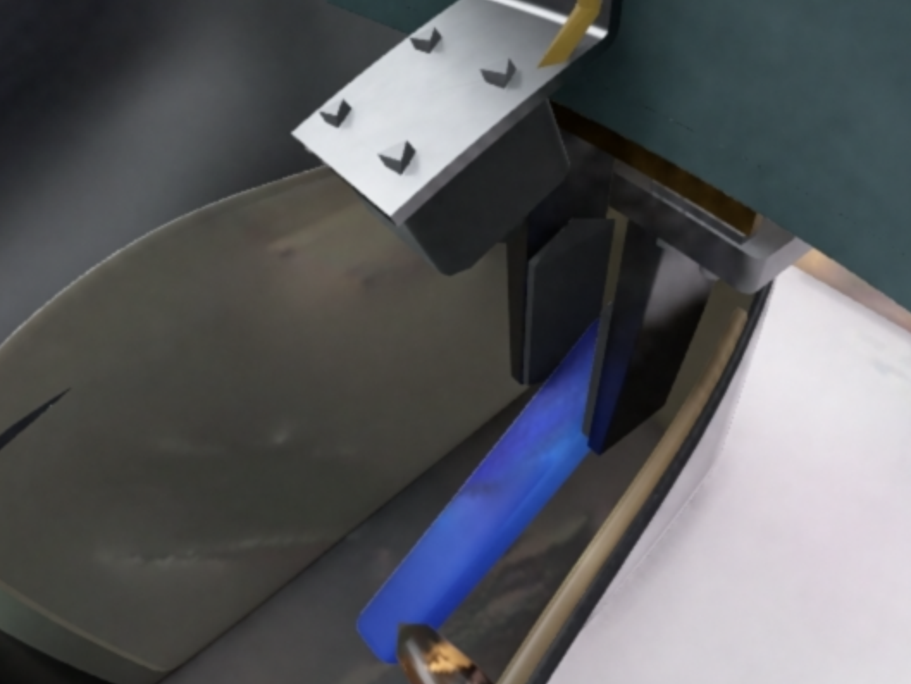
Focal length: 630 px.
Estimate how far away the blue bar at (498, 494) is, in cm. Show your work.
Actual span ≈ 2.0 cm
Edge pixels: (472, 473), (531, 521)
Apparent span = √((531 − 472)² + (521 − 473)²) = 76 px
Depth = focal length × actual span / apparent span = 630 × 2.0 / 76 = 16.6 cm
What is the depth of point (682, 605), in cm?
21.7
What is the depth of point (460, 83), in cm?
7.2
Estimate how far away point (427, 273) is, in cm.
18.2
